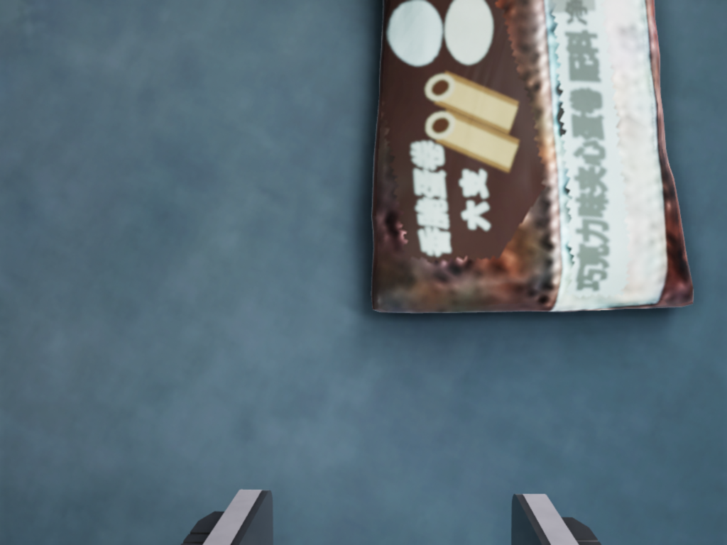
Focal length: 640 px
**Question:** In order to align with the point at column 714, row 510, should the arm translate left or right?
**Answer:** right

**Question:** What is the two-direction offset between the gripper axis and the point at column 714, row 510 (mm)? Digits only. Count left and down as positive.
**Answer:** -104, 20

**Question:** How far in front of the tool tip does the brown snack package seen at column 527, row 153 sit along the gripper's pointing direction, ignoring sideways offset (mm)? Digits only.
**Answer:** 61

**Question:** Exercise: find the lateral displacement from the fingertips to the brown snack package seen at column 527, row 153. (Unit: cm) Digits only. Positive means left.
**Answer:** -4.1

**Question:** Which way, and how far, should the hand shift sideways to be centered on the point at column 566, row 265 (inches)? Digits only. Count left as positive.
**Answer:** -2.1

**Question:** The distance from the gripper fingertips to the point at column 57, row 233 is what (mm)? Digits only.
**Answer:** 160

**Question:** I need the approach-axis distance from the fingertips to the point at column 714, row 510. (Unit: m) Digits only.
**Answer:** 0.069

